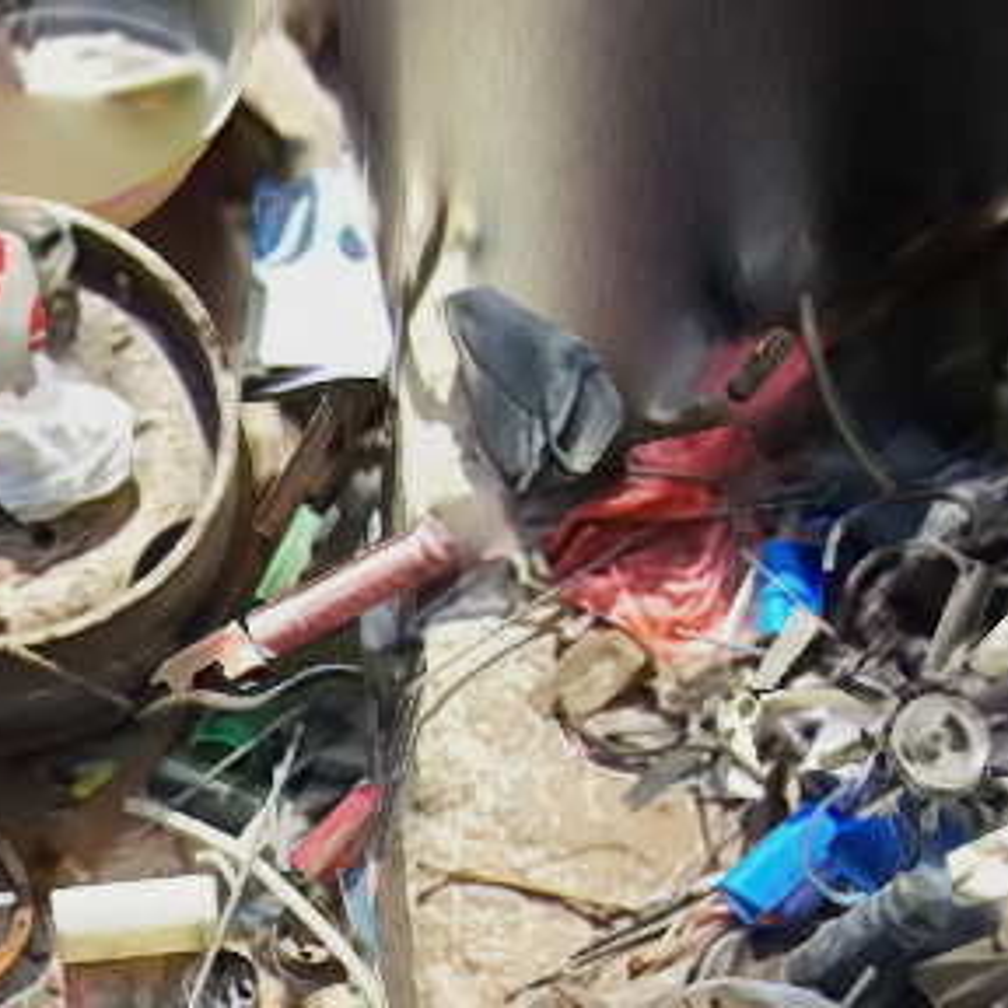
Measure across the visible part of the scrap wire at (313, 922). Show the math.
True size ≈ 14.7 cm
Edges: (254, 857), (381, 998)
Apparent size = √((381 - 254)² + (998 - 857)²) = 190 px
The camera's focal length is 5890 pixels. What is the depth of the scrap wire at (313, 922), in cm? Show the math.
Distance = focal length × true size / apparent size = 5890 × 14.7 / 190 = 455.7 cm
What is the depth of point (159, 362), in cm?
458.6
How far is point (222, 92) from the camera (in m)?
4.775
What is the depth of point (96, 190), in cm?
479.0
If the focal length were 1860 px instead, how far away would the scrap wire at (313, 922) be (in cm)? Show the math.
Distance = focal length × true size / apparent size = 1860 × 14.7 / 190 = 143.9 cm
